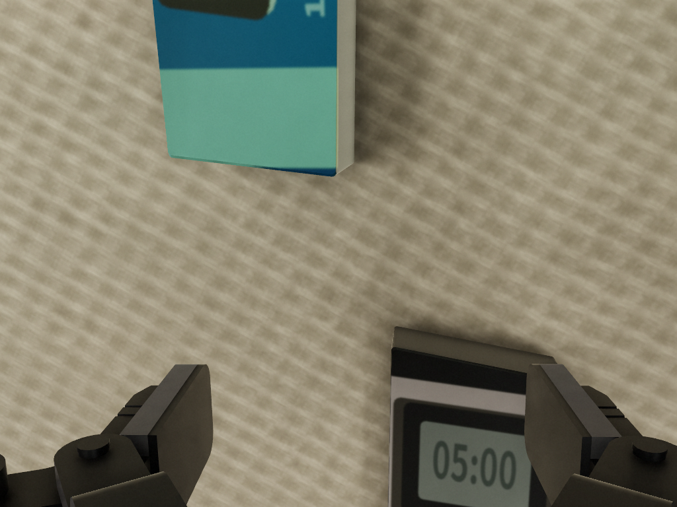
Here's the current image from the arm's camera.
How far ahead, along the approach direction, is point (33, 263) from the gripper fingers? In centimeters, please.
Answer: Approximately 8.3 centimeters
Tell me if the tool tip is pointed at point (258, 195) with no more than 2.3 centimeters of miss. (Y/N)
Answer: N
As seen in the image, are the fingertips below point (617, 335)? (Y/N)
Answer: Y
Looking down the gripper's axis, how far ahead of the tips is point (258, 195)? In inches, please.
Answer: Approximately 3.0 inches
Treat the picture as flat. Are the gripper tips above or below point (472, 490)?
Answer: Above
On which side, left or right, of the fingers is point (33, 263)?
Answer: Left
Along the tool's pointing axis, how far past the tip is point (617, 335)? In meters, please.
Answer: Approximately 0.068 meters
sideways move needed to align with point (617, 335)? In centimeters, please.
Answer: 8.2 centimeters to the right
